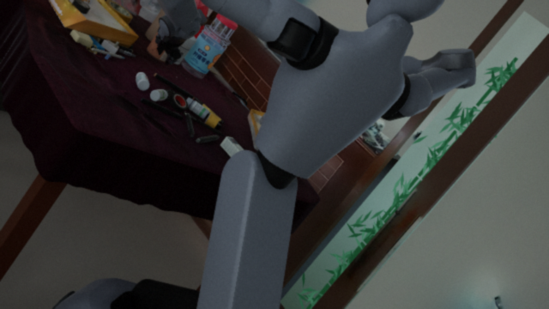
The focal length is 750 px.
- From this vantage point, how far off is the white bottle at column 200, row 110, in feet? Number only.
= 7.7
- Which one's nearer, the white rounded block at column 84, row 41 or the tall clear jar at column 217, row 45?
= white rounded block
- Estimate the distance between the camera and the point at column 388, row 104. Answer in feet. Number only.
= 6.2
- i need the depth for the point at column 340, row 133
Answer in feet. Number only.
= 6.2
